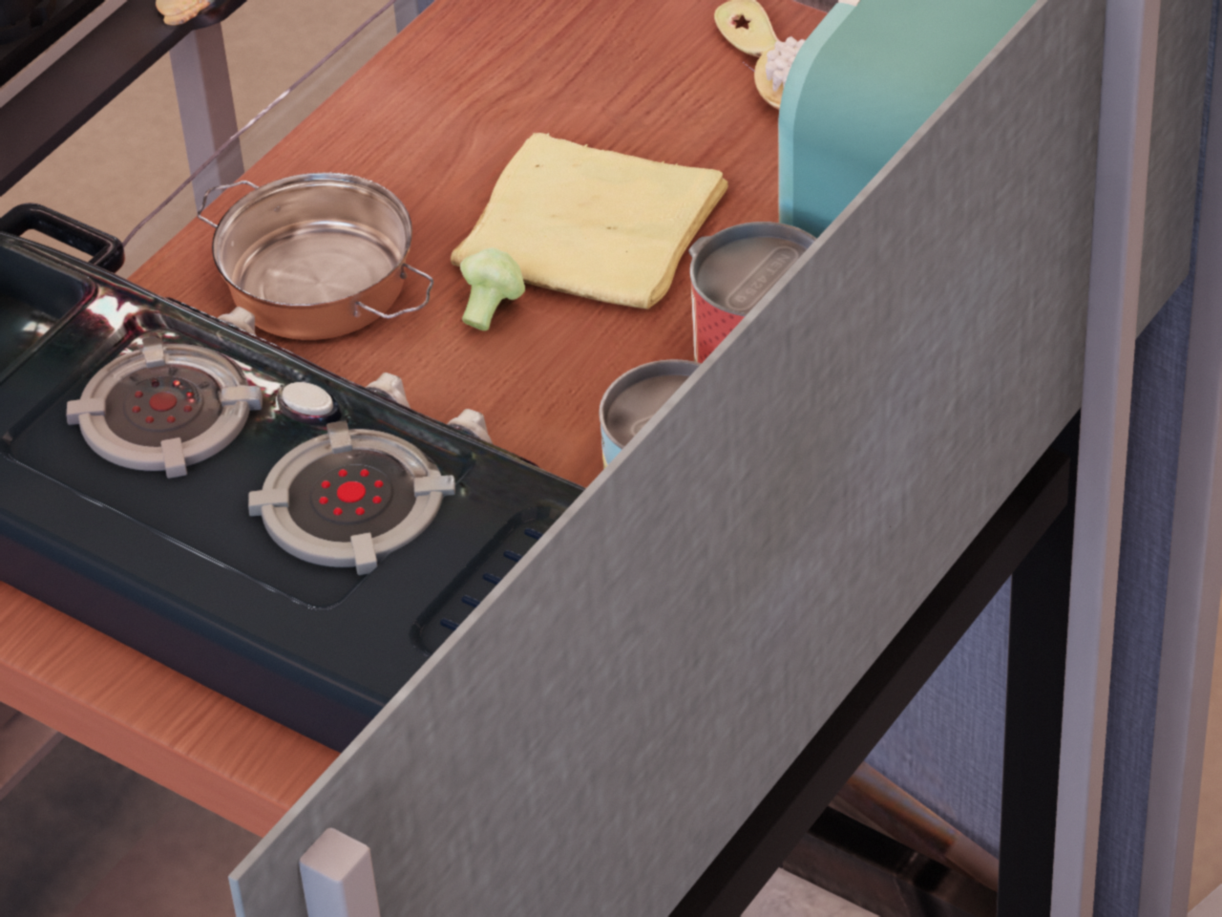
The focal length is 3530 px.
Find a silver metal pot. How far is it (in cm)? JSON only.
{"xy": [318, 256], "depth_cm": 177.3}
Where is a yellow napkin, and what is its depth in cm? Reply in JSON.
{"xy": [549, 187], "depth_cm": 179.1}
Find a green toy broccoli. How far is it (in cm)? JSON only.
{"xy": [486, 276], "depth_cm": 171.8}
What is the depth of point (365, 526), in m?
1.57
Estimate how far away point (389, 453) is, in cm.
160.7
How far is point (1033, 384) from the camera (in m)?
1.74
